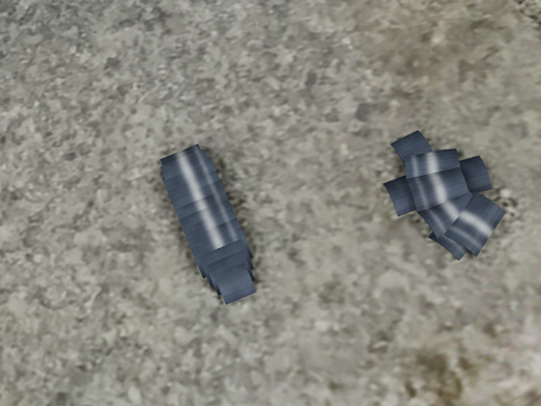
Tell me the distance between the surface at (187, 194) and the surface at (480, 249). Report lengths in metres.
approx. 0.130m

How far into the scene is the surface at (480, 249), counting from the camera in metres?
approx. 0.388m

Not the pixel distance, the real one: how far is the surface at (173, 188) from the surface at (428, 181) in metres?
approx. 0.113m

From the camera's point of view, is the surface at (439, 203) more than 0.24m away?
yep

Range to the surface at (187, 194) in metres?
approx. 0.399m

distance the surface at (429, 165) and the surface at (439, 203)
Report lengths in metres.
approx. 0.018m

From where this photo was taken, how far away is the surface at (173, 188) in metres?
approx. 0.400m

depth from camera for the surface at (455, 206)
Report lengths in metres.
approx. 0.392m

